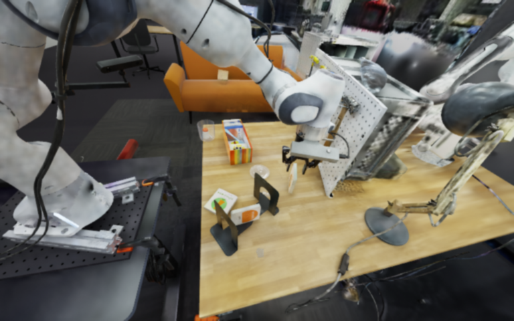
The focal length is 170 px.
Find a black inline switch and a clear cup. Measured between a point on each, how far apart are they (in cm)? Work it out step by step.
Black inline switch: pixel (340, 269), depth ≈ 50.5 cm
Clear cup: pixel (209, 124), depth ≈ 94.2 cm
Offset across the image ≈ 74.5 cm
Depth offset = 94.2 - 50.5 = 43.7 cm
Straight-line distance = √(offset across the image² + depth offset²) = √(74.5² + 43.7²) = 86.4 cm
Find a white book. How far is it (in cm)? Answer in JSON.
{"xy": [242, 215], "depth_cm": 55.7}
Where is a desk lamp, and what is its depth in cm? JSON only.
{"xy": [478, 105], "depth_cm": 42.5}
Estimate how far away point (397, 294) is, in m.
1.106
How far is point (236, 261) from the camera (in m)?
0.517
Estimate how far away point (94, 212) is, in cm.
49.7
